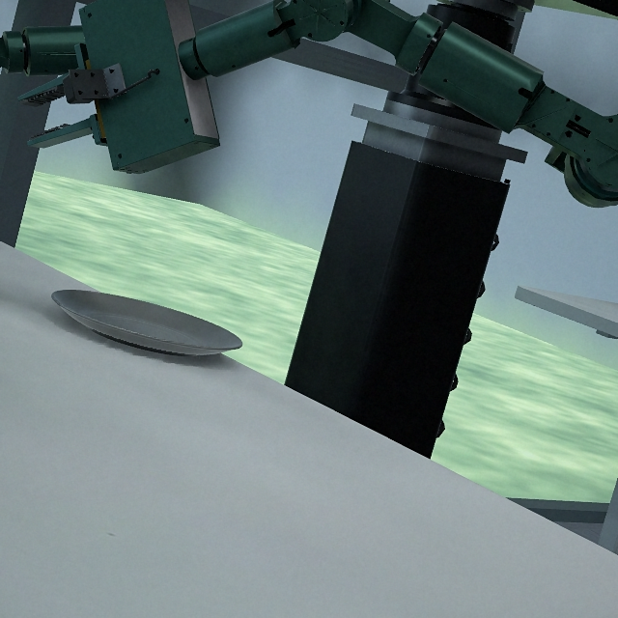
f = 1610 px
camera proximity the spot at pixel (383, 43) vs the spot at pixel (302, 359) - The spot at pixel (383, 43).
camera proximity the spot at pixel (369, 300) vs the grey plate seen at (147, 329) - The grey plate seen at (147, 329).
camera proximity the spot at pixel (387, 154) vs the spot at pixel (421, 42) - The spot at pixel (421, 42).
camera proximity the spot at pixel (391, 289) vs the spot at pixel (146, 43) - The spot at pixel (146, 43).
